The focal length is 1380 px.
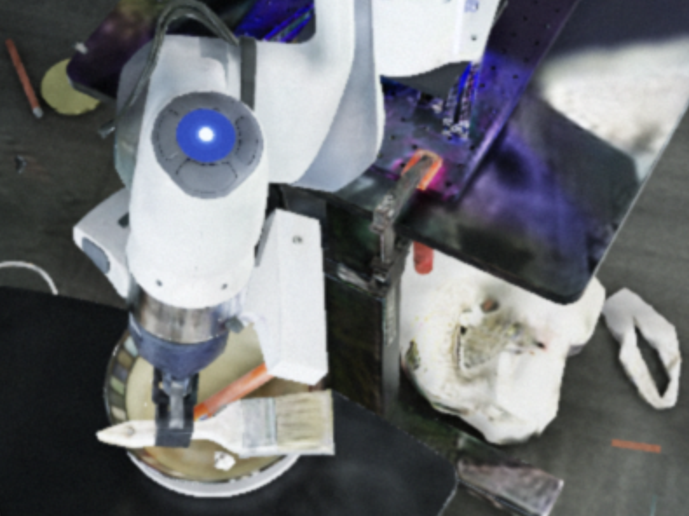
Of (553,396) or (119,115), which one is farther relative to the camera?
(553,396)

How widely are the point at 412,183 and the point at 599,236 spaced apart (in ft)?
0.609

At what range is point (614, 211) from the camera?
4.435ft

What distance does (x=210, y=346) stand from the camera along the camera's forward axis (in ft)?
3.229

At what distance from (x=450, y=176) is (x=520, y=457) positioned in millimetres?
781

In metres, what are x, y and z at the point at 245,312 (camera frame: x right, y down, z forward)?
(-0.071, 0.039, 0.978)

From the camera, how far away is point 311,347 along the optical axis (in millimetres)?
974

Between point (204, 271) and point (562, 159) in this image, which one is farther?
point (562, 159)

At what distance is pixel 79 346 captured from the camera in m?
1.327

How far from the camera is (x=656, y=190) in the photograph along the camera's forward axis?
2.287 metres

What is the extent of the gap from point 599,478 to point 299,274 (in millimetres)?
1129

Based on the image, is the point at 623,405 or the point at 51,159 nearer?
the point at 623,405

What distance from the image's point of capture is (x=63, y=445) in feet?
4.164

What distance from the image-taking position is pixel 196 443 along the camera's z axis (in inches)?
49.28

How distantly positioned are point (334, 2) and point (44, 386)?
574 millimetres

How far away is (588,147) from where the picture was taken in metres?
1.394

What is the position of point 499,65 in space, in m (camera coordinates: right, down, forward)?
(0.160, -0.199, 1.438)
